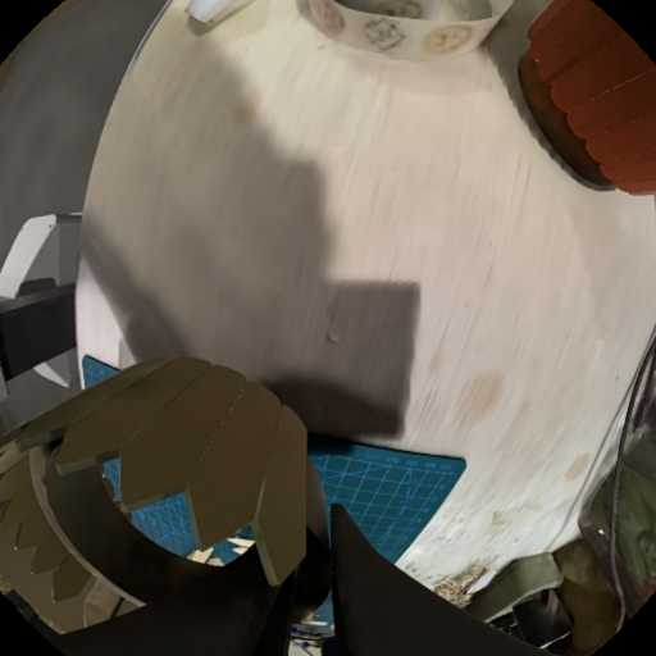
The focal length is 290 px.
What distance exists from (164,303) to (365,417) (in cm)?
10.5

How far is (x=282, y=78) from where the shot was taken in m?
0.089

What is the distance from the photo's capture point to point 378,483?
134 millimetres

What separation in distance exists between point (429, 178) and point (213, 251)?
0.301 feet

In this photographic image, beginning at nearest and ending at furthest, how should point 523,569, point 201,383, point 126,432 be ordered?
point 126,432, point 201,383, point 523,569

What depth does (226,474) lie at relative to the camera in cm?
4.2

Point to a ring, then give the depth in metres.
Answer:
(218,433), 0.051 metres

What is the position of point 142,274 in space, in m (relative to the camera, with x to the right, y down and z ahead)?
(-0.086, -0.025, 0.114)

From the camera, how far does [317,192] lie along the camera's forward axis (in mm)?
102

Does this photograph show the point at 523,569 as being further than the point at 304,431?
Yes

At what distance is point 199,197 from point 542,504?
281 mm

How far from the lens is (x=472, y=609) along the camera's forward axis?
16.8 cm

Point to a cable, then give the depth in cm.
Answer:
(646,361), 10.5 cm

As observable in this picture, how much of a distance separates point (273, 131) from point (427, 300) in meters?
0.092

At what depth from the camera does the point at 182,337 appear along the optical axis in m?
0.121

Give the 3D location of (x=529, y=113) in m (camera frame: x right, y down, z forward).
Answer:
(0.093, -0.099, 0.084)

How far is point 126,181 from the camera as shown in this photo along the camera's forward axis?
102mm

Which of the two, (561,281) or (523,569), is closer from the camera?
(561,281)

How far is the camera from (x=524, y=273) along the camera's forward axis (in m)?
0.105
